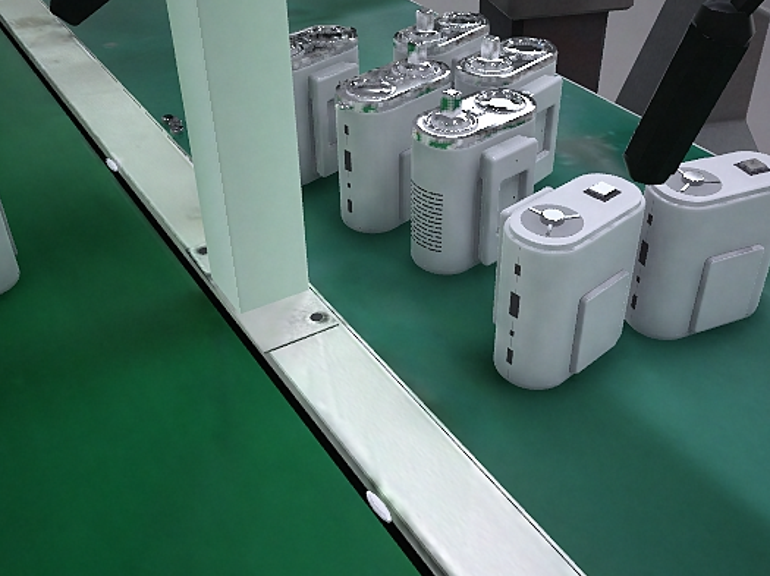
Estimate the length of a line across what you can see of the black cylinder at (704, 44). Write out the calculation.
Real size ~ 1.1 cm
Endpoints: (685, 32), (737, 64)
Size in the image = sqrt((737 - 685)**2 + (64 - 32)**2) = 61 px
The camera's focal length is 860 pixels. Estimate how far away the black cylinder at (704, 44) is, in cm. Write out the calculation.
Depth = focal length * real size / size in the image = 860 * 1.1 / 61 = 15.5 cm
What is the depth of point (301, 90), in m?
0.49
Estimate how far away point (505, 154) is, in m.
0.41
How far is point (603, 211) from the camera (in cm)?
35.8
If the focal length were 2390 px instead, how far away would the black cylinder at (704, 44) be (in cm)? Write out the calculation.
Depth = focal length * real size / size in the image = 2390 * 1.1 / 61 = 43.1 cm
